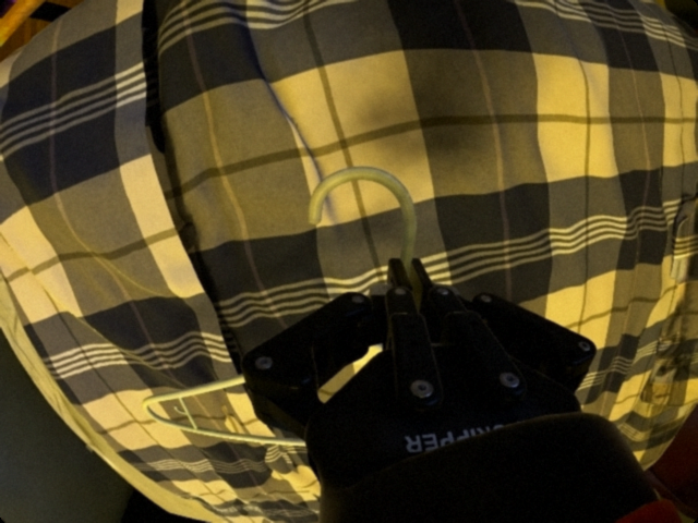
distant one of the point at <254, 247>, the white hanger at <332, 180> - The point at <254, 247>.
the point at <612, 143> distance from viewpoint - 0.260m.
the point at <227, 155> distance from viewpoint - 0.242m.
